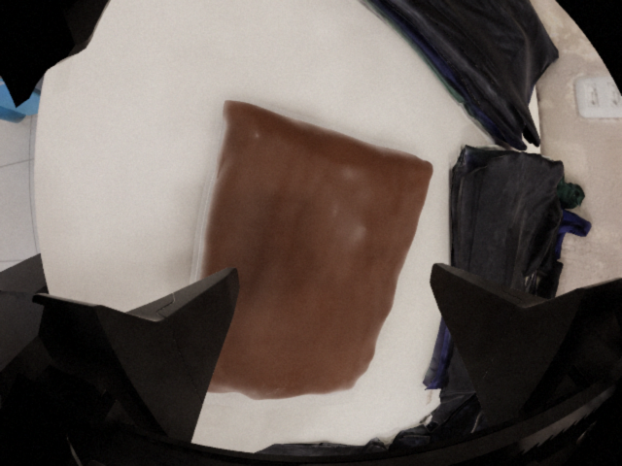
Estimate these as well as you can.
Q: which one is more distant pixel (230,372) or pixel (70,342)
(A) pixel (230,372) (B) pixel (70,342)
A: (A) pixel (230,372)
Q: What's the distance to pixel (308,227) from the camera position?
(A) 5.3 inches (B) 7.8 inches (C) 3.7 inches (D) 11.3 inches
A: (B) 7.8 inches
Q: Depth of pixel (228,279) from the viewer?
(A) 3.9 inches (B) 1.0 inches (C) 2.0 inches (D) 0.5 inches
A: (A) 3.9 inches
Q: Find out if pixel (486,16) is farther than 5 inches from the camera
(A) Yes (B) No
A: (A) Yes
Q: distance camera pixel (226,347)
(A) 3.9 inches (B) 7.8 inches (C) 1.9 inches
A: (B) 7.8 inches
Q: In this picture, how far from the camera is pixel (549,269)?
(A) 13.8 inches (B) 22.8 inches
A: (A) 13.8 inches
